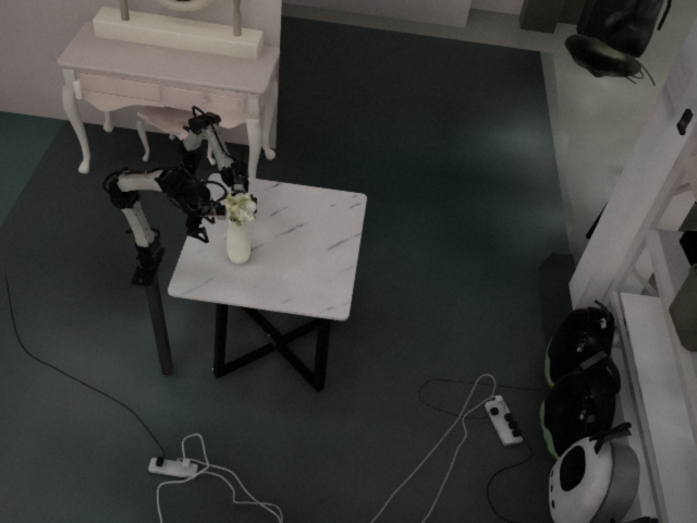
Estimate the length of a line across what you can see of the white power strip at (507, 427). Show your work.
True size ≈ 23.1 cm
Edge pixels: (493, 399), (515, 443)
Apparent size = √((515 − 493)² + (443 − 399)²) = 49 px
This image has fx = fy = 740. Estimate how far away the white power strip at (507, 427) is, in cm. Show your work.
Depth = focal length × true size / apparent size = 740 × 23.1 / 49 = 348.9 cm
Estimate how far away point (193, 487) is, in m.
3.128
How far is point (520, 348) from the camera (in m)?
3.799
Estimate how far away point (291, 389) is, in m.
3.501
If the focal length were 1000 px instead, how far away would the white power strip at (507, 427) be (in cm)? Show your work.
Depth = focal length × true size / apparent size = 1000 × 23.1 / 49 = 471.4 cm
